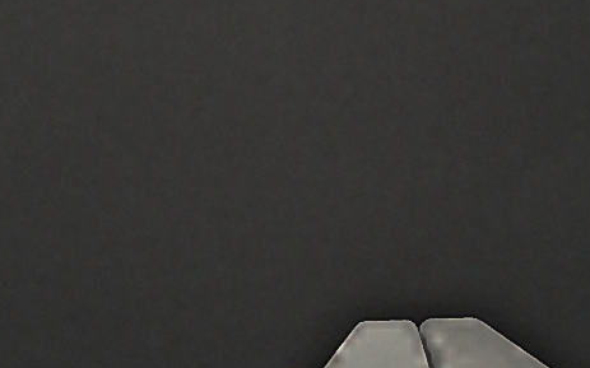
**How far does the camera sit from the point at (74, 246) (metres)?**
Approximately 0.114 meters.

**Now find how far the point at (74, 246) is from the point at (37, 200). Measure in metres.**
Approximately 0.004 meters.

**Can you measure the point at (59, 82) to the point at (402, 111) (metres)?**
Approximately 0.025 meters.

